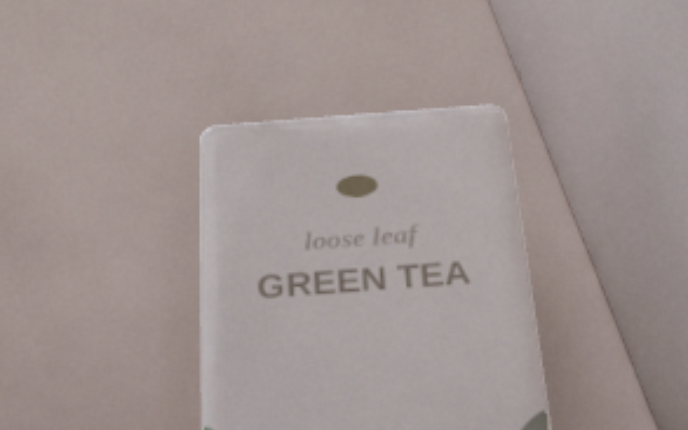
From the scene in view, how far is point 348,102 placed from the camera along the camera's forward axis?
0.30 metres

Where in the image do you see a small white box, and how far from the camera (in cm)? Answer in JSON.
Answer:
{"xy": [320, 374], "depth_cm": 19.0}

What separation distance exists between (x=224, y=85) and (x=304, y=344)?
12.9 cm

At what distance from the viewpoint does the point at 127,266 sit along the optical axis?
283 mm

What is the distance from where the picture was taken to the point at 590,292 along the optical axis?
275 millimetres

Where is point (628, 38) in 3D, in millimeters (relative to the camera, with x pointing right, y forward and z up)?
(53, 221, 33)

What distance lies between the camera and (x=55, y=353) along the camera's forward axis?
27.4 cm

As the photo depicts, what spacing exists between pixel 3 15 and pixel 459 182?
6.68 inches

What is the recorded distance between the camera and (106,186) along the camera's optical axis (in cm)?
29.4

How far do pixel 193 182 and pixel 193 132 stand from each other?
15 millimetres

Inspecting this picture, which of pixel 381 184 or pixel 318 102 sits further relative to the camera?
pixel 318 102

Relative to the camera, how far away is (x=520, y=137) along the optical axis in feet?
0.97

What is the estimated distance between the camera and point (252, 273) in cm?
19.8

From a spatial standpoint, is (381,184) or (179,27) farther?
(179,27)

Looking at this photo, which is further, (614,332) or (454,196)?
(614,332)

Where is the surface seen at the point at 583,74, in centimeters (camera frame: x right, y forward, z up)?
(5.2, 25.2, 3.0)

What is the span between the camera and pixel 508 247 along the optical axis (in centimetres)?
19.8

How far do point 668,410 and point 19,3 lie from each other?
0.20m
